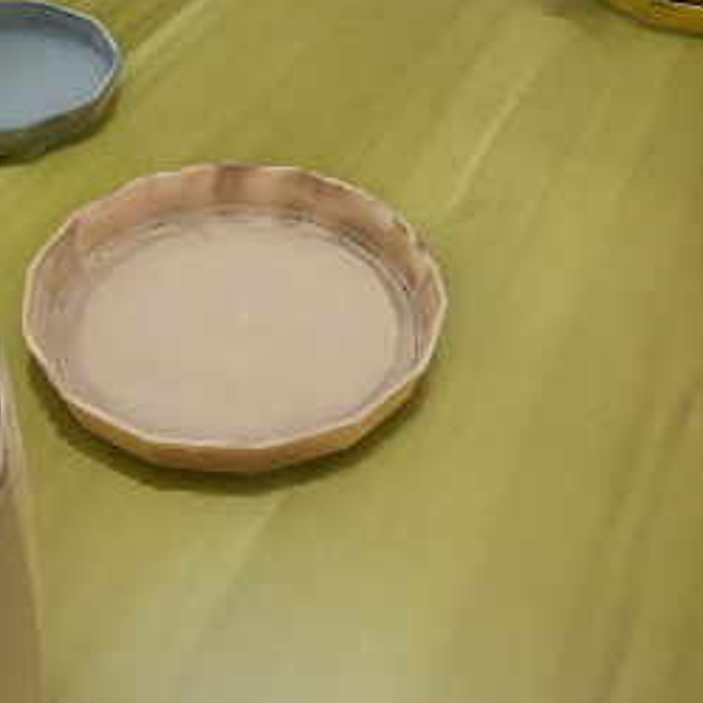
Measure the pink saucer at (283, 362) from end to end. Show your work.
Actual size ~ 13.8 cm
Opposite edges: (23, 301), (437, 333)
Apparent size = sqrt((437 - 23)**2 + (333 - 301)**2) = 415 px
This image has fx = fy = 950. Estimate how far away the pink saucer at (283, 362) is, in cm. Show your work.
Distance = focal length * actual size / apparent size = 950 * 13.8 / 415 = 31.6 cm
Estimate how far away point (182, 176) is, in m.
0.36
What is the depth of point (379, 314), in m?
0.34
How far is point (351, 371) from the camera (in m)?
0.32
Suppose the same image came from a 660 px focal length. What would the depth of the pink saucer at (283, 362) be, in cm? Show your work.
Distance = focal length * actual size / apparent size = 660 * 13.8 / 415 = 21.9 cm
